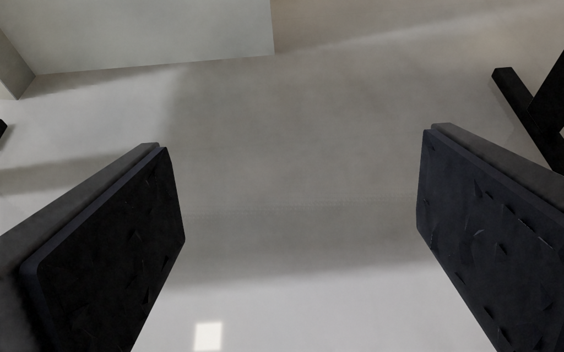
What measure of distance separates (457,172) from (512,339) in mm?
25

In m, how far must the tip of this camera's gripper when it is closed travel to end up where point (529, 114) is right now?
1.038

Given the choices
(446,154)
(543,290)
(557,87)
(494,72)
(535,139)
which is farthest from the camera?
(494,72)

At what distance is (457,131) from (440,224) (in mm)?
18

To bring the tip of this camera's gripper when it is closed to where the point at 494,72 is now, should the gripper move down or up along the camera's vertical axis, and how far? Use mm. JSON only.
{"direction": "up", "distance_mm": 298}

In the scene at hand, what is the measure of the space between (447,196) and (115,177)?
0.188 ft

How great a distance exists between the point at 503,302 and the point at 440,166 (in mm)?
26

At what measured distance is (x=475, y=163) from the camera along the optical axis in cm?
5.5

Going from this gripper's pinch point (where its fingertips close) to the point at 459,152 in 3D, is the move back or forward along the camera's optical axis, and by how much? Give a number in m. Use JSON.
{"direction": "back", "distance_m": 0.021}

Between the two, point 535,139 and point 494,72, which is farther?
point 494,72

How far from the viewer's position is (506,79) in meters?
0.985

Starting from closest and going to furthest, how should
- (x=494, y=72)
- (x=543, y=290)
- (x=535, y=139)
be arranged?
(x=543, y=290), (x=535, y=139), (x=494, y=72)

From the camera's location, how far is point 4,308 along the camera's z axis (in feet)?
0.116

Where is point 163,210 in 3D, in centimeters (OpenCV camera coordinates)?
(-2.4, 0.7, 7.2)

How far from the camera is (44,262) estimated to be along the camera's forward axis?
0.127 feet

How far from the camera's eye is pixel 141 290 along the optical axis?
60 mm

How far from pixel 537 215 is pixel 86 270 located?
0.055 meters

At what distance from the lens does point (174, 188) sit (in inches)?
3.10

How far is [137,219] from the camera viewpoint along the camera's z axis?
0.061m

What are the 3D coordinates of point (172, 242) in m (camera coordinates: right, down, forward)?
(-0.023, 0.014, 0.076)

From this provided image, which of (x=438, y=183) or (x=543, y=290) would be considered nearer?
(x=543, y=290)

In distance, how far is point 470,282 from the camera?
2.24 inches

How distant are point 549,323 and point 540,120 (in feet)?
3.349

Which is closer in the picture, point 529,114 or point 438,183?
point 438,183

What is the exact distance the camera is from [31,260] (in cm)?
3.8

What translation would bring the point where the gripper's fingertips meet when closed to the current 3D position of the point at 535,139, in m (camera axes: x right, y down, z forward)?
(0.616, -0.092, 0.793)

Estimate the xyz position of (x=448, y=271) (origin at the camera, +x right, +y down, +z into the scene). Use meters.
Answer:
(0.031, 0.018, 0.066)
